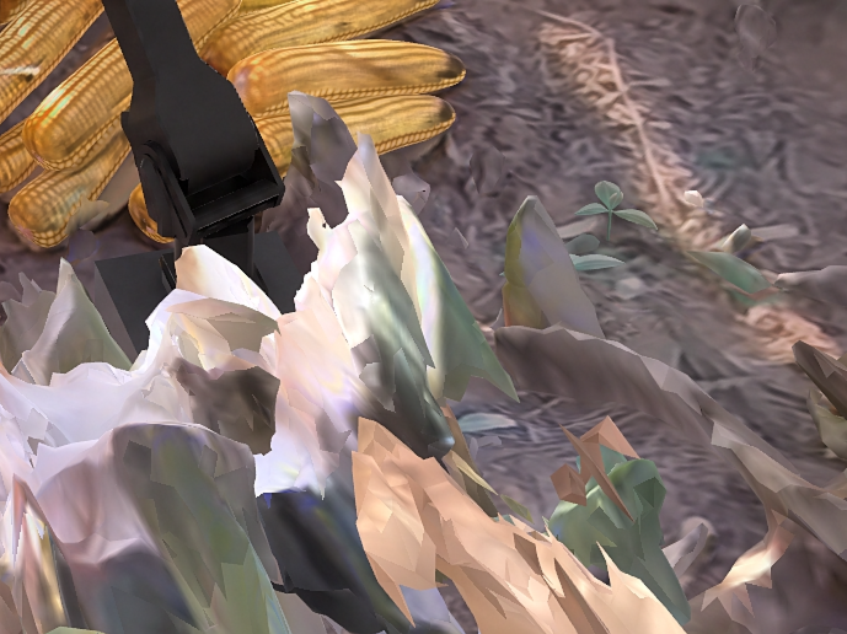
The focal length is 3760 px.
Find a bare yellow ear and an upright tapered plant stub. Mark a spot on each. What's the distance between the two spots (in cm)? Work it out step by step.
Bare yellow ear: pixel (22, 54), depth: about 294.0 cm
Upright tapered plant stub: pixel (521, 309), depth: about 282.3 cm
Offset across the image: about 43.5 cm
Depth offset = 294.0 - 282.3 = 11.7 cm
Straight-line distance = sqrt(offset across the image^2 + depth offset^2) = sqrt(43.5^2 + 11.7^2) = 45.0 cm
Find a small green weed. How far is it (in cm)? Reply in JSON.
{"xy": [601, 189], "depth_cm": 295.7}
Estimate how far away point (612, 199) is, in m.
2.943
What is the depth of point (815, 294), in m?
2.913
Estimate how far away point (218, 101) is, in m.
2.642
